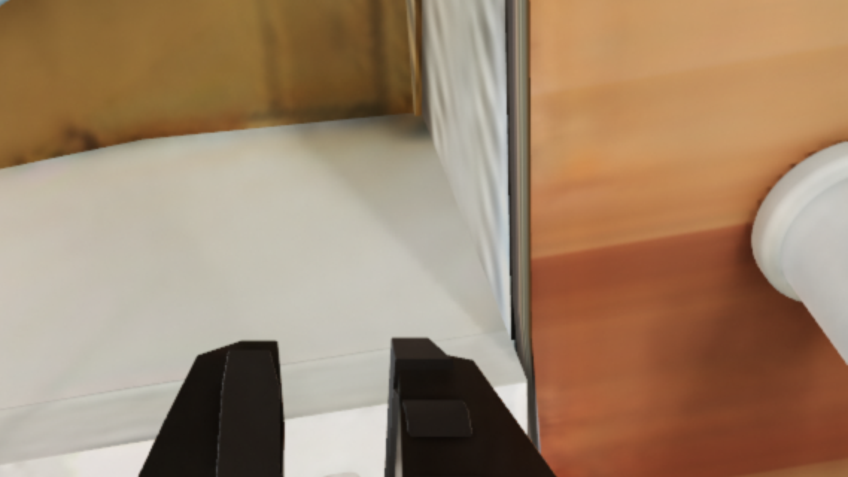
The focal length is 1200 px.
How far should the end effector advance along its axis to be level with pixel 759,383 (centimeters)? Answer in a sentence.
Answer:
Projected onto the approach axis, the distance from the fingertips to pixel 759,383 comes to 5.4cm.
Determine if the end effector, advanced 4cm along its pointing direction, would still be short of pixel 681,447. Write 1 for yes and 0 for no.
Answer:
1
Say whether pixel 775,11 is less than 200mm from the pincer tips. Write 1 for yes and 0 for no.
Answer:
1
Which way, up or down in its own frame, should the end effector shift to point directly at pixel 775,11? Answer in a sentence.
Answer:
For pointing at pixel 775,11, the required vertical shift in the gripper frame is up.
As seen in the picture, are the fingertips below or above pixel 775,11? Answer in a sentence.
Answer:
The fingertips appear below pixel 775,11 in the picture.
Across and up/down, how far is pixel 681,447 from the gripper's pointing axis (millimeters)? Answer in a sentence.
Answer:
The sideways and vertical offset from the gripper's axis to pixel 681,447 is 67mm to the right and 43mm down.
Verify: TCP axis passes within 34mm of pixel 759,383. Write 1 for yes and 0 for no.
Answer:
0
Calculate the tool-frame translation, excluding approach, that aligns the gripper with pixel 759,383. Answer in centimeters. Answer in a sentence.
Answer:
The sideways and vertical offset from the gripper's axis to pixel 759,383 is 7.9cm to the right and 2.8cm down.
